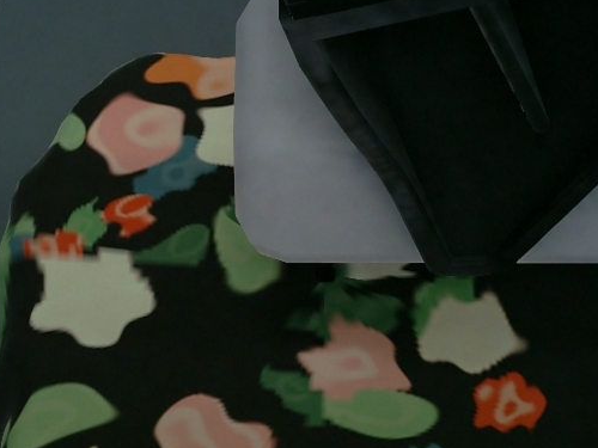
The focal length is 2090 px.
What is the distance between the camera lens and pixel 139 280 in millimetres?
381

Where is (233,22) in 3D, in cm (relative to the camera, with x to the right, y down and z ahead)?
(-1.6, -4.9, 50.2)

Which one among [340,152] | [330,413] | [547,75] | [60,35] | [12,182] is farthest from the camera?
[60,35]

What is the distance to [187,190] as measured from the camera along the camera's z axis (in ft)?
1.30

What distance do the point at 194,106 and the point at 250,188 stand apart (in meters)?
0.10

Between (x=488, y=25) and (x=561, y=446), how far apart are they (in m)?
0.12

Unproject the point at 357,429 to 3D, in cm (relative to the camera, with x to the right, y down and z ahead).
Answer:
(1.0, 3.5, 35.9)

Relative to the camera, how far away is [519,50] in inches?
10.75

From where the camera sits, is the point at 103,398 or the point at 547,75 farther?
the point at 103,398

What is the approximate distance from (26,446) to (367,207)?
0.270 ft

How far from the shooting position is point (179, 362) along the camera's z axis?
0.37 metres

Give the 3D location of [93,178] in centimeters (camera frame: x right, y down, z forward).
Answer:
(-3.9, -0.9, 39.8)

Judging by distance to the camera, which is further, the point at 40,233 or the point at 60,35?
the point at 60,35

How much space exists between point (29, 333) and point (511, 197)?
0.11 m

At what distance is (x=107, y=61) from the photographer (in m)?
0.49

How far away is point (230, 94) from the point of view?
412mm

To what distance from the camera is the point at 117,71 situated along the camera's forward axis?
16.46 inches

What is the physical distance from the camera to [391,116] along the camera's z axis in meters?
0.29

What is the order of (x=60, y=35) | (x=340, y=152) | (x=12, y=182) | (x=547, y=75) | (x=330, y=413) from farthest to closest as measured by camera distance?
(x=60, y=35) → (x=12, y=182) → (x=330, y=413) → (x=340, y=152) → (x=547, y=75)

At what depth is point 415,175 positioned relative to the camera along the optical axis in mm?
299

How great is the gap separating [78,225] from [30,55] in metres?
0.11

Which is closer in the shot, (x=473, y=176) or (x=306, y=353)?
(x=473, y=176)

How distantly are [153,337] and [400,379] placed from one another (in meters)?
0.04
